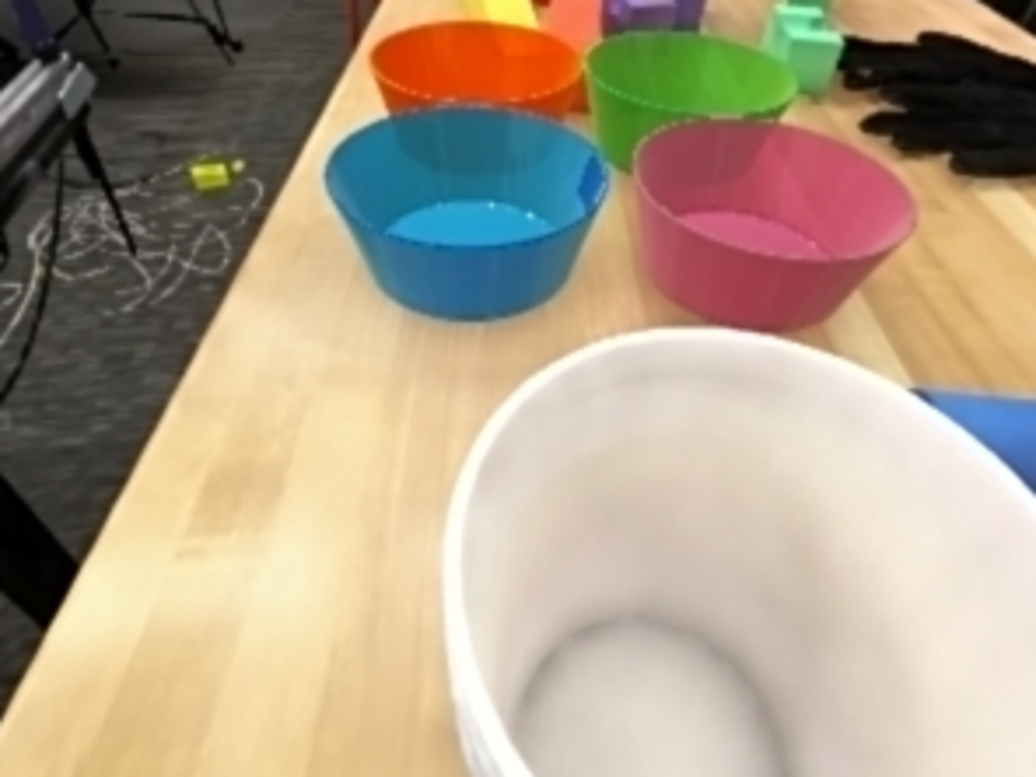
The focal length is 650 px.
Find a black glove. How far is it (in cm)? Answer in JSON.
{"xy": [953, 61], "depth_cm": 49.5}
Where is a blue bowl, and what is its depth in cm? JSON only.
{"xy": [512, 190], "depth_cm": 33.3}
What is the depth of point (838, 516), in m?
0.112
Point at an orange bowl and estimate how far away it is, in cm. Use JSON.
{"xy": [491, 54], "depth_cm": 41.1}
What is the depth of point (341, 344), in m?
0.262
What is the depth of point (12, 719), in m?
0.162
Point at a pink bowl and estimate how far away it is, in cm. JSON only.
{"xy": [712, 211], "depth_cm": 34.3}
